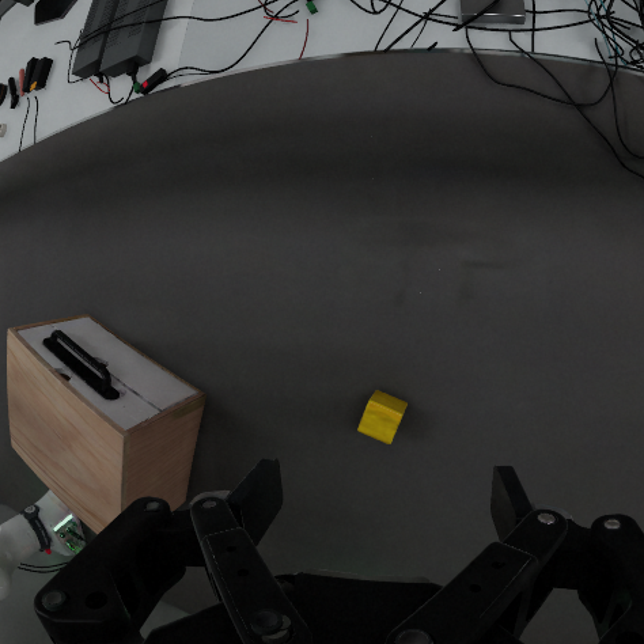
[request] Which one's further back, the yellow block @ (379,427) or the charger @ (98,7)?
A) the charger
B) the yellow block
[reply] A
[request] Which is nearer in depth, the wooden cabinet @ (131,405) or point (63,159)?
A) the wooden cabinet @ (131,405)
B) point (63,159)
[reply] A
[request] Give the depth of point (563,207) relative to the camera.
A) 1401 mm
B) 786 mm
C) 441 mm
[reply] C
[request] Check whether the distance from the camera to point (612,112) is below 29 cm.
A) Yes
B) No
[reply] B
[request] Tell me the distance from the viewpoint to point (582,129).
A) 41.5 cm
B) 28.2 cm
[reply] A
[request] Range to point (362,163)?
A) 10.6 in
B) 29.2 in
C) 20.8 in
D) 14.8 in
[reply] C
